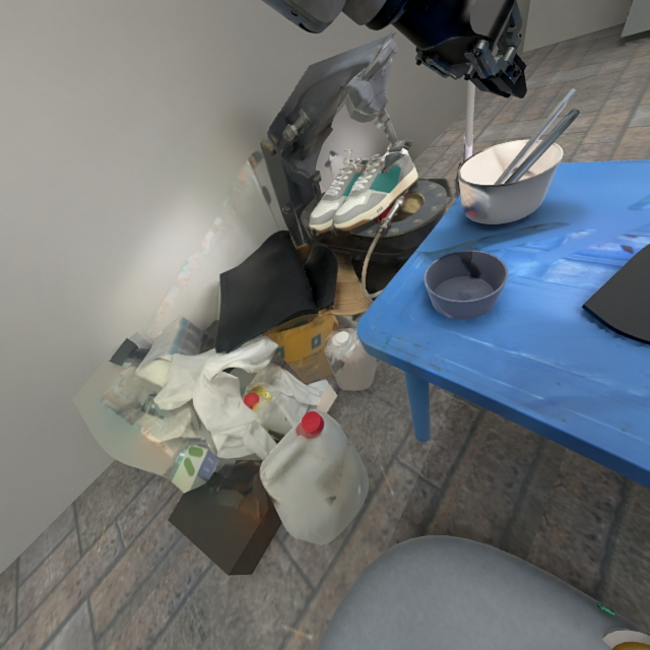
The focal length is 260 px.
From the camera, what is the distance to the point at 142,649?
1.937 feet

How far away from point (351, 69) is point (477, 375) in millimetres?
587

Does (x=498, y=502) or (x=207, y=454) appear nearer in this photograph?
(x=498, y=502)

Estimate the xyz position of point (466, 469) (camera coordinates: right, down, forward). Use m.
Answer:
(0.319, 0.326, 0.582)

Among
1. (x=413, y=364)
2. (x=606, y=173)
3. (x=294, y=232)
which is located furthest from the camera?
(x=294, y=232)

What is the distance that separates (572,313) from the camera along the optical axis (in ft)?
0.82

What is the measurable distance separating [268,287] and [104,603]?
0.93 meters

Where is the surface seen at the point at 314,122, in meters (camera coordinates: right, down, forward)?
(-0.025, -0.471, 0.601)

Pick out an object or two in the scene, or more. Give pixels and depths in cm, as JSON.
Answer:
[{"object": "white plastic jug", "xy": [323, 472], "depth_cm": 47.4}, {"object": "small dark grey container", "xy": [453, 291], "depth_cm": 31.2}, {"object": "white plastic bag", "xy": [196, 378], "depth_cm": 59.3}, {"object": "black sheet", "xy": [250, 284], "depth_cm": 73.7}, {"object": "clear plastic bottle", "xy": [341, 359], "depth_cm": 64.7}]

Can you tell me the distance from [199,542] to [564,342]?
29.39 inches

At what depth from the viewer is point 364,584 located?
35.3cm

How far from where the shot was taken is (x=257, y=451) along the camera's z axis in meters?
0.58

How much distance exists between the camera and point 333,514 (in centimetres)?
47.1

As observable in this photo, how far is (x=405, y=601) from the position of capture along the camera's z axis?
0.31m

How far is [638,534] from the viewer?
44.6cm

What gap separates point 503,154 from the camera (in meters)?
0.36

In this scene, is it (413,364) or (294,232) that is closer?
(413,364)

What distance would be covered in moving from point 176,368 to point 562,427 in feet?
2.25
